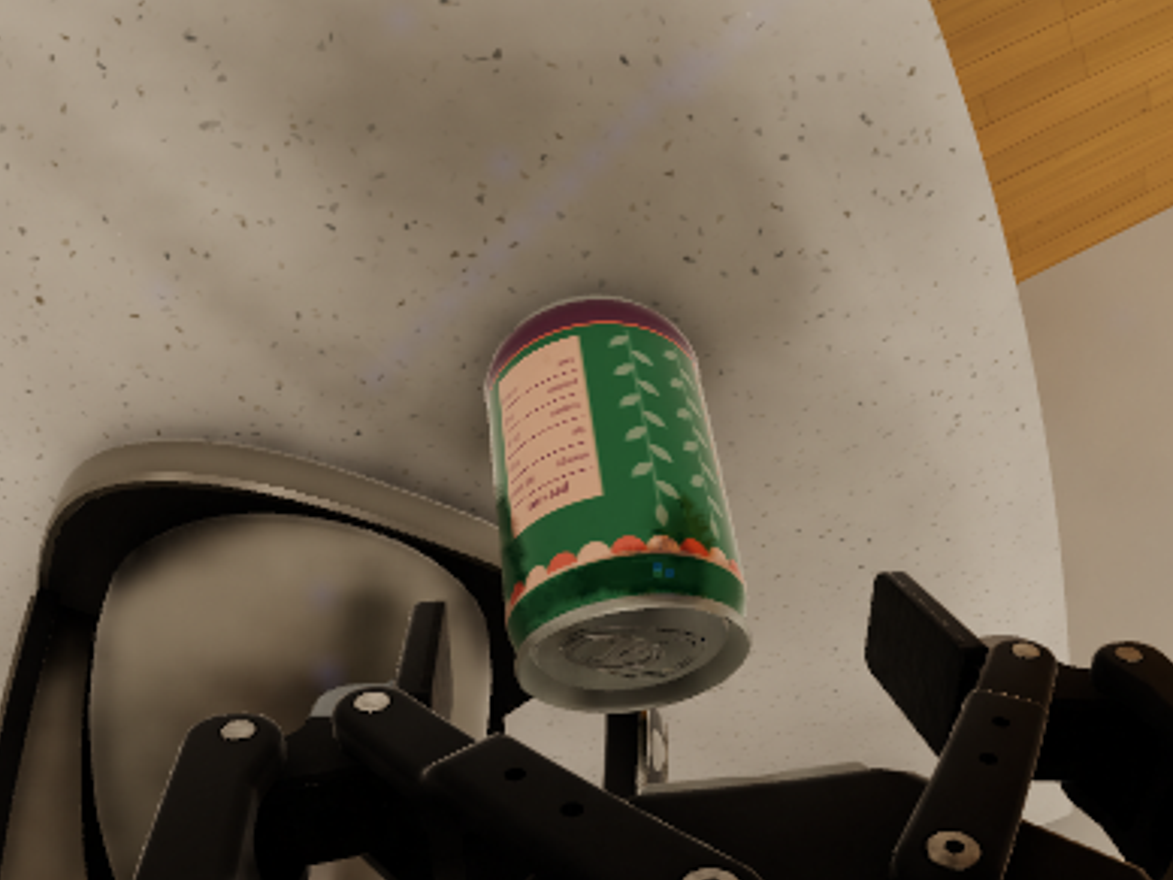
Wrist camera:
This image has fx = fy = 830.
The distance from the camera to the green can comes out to 16.4 centimetres.
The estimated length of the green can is 10.1 centimetres.
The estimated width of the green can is 5.1 centimetres.
